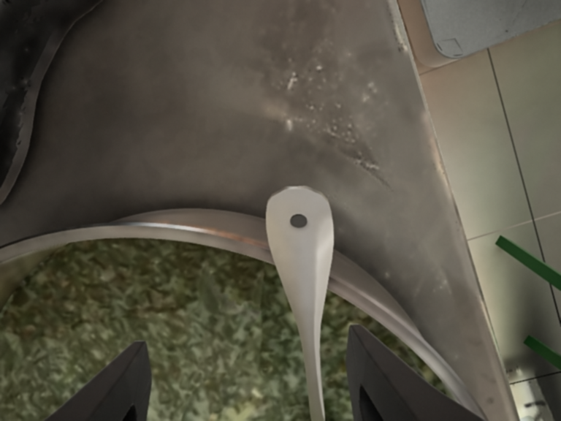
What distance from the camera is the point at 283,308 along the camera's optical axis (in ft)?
1.019

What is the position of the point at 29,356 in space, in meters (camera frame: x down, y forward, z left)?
(0.115, 0.343, 0.197)

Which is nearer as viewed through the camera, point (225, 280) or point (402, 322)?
point (402, 322)

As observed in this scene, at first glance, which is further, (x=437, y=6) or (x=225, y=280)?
(x=437, y=6)

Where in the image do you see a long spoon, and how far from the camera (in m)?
(307,260), 0.191 m

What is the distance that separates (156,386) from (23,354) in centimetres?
10.9

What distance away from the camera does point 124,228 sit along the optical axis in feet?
0.703

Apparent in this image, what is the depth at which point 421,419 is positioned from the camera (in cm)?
6.8

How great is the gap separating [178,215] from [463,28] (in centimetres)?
81.9

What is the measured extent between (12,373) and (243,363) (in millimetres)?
189

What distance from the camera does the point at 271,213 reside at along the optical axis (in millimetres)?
176

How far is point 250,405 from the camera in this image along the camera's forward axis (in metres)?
0.332

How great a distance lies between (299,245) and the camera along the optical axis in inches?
7.28

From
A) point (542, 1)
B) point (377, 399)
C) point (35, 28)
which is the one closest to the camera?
point (377, 399)

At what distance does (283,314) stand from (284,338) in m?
0.019

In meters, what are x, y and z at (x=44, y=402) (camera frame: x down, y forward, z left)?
(0.155, 0.352, 0.191)

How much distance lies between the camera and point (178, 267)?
312mm

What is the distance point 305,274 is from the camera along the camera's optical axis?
0.648ft
